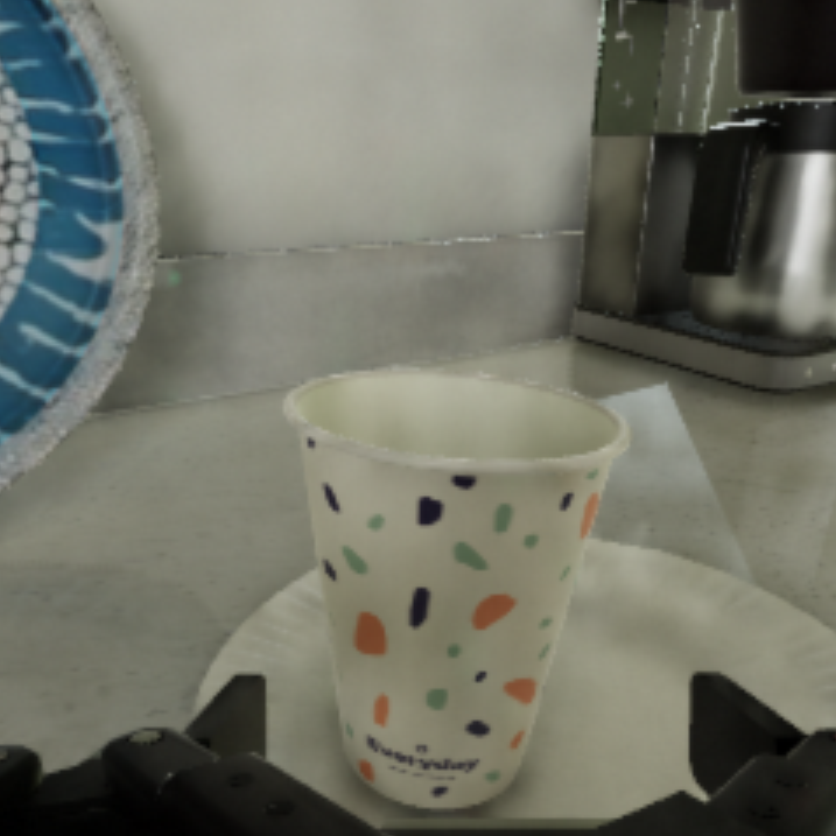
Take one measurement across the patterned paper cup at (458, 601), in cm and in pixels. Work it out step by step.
Physical span ≈ 13.2 cm
Endpoints: (458, 370), (458, 808)
Apparent span = 808 − 370 = 438 px
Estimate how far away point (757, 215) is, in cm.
59.7
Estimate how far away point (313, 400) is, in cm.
20.8
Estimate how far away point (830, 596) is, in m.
0.330
